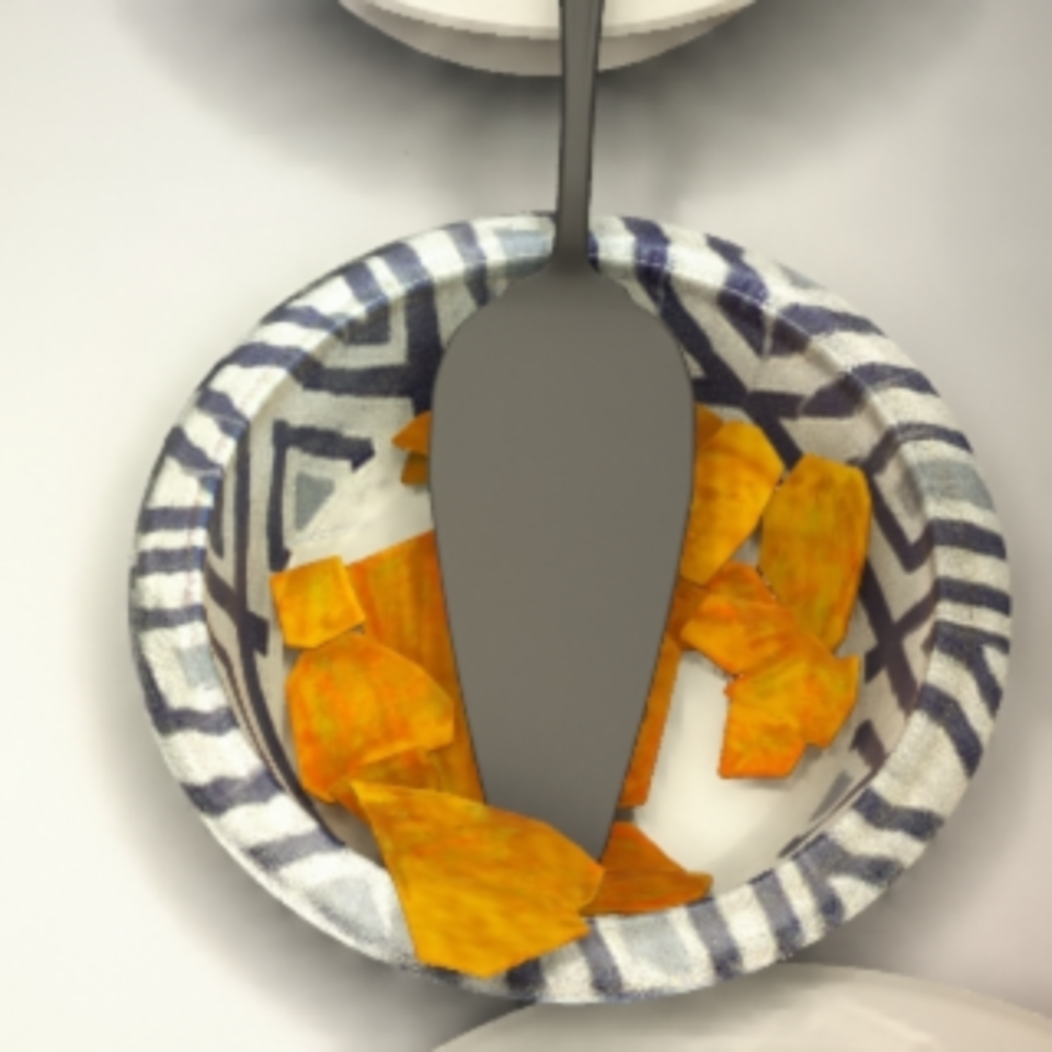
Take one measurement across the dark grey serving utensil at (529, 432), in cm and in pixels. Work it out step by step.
Physical size ≈ 4.7 cm
Edges: (431, 432), (696, 432)
Size in pixels = 696 - 431 = 265 px
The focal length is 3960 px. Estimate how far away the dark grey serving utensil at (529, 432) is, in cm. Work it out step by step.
Depth = focal length × physical size / size in pixels = 3960 × 4.7 / 265 = 70.2 cm
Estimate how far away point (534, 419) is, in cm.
70.2
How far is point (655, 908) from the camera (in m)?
0.672
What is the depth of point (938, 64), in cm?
77.7
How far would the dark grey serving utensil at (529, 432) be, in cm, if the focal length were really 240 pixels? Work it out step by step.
Depth = focal length × physical size / size in pixels = 240 × 4.7 / 265 = 4.3 cm
